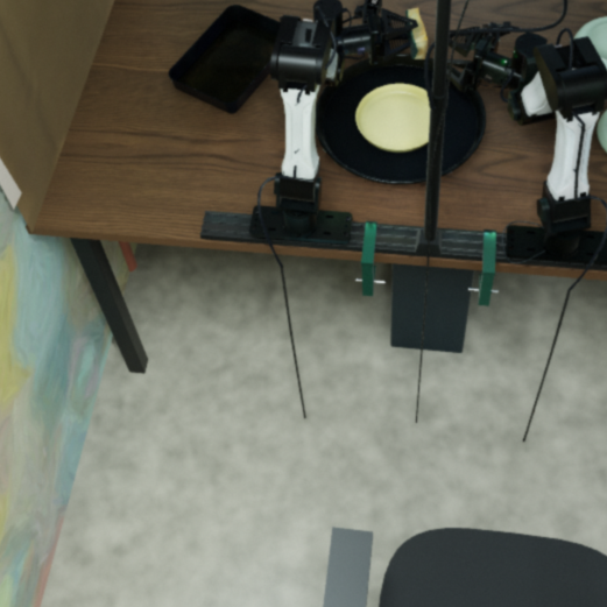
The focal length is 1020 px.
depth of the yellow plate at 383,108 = 2.19 m
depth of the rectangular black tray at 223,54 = 2.31 m
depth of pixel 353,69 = 2.24 m
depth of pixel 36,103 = 2.05 m
